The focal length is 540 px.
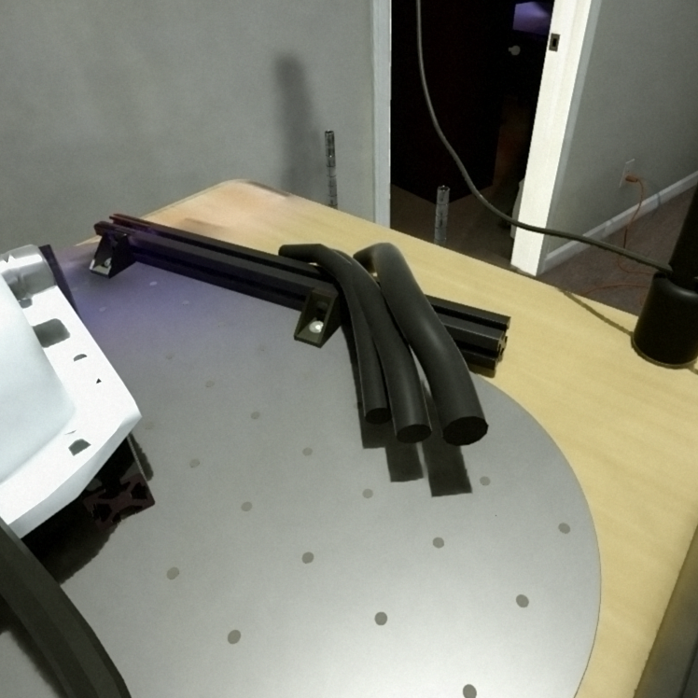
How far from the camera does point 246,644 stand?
21.8 centimetres

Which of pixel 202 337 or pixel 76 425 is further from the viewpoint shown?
pixel 202 337

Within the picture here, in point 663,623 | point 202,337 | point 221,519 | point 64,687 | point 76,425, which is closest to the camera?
point 64,687

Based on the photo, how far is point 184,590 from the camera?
0.236m

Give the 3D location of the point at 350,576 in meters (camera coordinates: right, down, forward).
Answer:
(0.001, 0.095, 0.235)

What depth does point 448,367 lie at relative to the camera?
9.56 inches

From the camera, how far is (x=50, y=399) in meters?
0.226

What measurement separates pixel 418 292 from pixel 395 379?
5.1 cm

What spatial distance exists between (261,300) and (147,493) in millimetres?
166

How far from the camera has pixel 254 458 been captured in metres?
0.284

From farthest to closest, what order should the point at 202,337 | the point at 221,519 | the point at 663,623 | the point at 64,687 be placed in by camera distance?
the point at 202,337, the point at 221,519, the point at 663,623, the point at 64,687

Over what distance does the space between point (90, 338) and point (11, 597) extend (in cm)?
13.9

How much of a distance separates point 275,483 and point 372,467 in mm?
48

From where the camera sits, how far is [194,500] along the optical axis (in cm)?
26.8

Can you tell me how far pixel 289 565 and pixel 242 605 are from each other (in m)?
0.023

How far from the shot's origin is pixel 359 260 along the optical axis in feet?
1.268

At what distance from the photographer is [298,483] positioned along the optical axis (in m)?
0.271

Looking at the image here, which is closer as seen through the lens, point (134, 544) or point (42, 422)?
point (42, 422)

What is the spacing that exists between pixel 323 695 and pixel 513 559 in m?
0.092

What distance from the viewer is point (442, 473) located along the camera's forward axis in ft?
0.884

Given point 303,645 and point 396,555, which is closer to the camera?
point 303,645

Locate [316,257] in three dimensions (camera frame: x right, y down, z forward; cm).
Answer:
(-2.1, -6.2, 36.4)

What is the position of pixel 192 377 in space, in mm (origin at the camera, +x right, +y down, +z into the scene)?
(-93, 16, 333)
